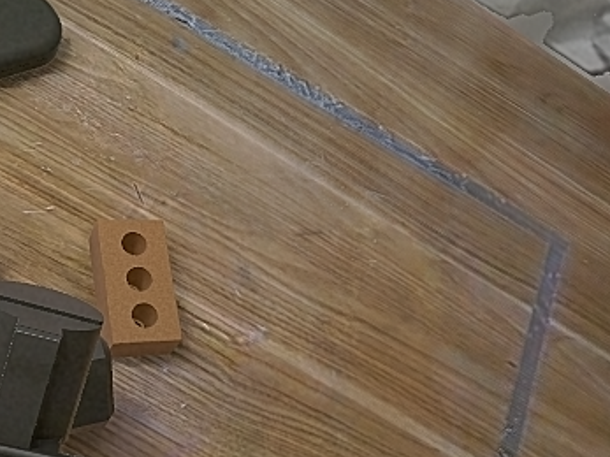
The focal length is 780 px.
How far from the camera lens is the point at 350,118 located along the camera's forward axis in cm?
77.5

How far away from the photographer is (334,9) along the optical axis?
834mm

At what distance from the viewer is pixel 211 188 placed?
0.67 metres

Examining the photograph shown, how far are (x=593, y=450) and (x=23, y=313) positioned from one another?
1.879 feet

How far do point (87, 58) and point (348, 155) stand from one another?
0.25 meters

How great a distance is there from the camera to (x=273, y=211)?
27.04 inches

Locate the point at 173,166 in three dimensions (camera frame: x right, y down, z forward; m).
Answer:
(-0.113, -0.053, 0.663)

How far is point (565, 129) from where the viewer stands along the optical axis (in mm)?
903

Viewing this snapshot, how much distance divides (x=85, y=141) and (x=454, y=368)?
1.219 feet

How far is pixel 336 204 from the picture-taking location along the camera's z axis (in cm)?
72.1

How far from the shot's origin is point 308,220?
69.9cm

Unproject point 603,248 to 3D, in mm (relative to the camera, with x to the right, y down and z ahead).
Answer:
(302, 23, 844)

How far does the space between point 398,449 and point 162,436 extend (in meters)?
0.20

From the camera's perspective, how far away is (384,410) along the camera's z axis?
64.5cm

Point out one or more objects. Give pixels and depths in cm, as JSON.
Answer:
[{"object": "brown brick", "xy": [141, 261], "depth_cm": 57.1}]

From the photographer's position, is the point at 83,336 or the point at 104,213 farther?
the point at 104,213
